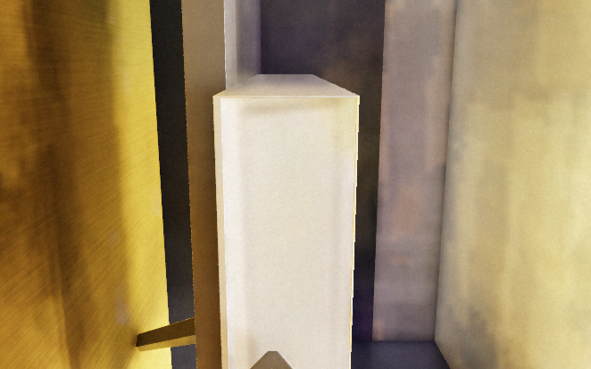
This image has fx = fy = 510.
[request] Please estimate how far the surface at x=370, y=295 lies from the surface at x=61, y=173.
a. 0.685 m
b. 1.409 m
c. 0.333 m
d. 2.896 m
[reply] c.
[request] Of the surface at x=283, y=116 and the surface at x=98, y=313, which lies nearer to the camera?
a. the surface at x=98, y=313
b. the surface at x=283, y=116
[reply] b.
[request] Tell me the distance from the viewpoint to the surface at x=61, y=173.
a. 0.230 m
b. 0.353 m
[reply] b.
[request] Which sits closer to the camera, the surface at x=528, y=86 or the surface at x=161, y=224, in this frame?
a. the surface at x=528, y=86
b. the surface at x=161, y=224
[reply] a.
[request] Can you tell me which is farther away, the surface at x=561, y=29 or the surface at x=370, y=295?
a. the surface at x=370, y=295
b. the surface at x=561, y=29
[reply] a.
